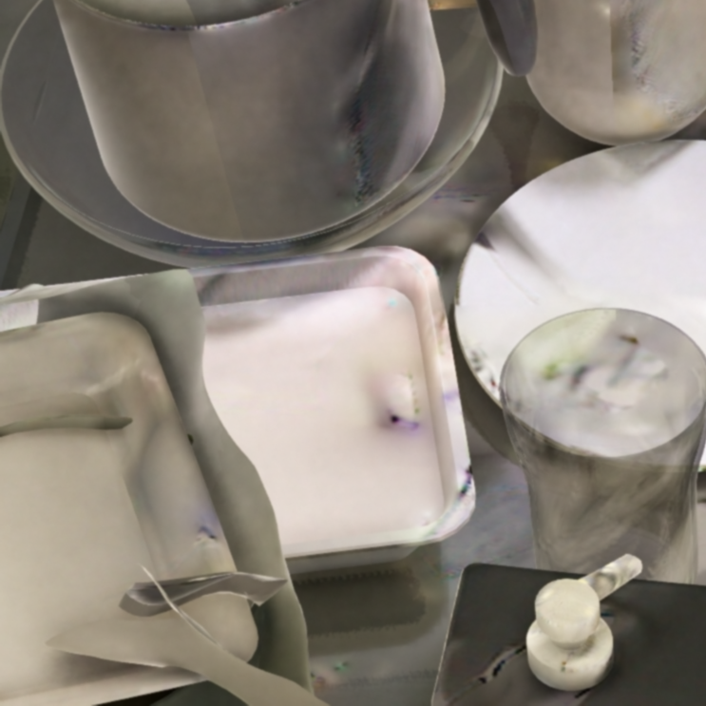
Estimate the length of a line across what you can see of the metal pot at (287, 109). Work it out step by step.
Actual size ≈ 14.9 cm
Edge pixels: (86, 109), (442, 109)
Size in pixels = 442 − 86 = 356 px
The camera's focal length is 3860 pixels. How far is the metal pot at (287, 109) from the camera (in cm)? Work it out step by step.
Distance from the camera = focal length × actual size / size in pixels = 3860 × 14.9 / 356 = 161.6 cm
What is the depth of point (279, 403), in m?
1.512
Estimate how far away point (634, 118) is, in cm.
160.8
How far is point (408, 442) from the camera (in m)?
1.493
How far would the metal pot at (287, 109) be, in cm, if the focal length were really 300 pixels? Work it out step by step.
Distance from the camera = focal length × actual size / size in pixels = 300 × 14.9 / 356 = 12.6 cm
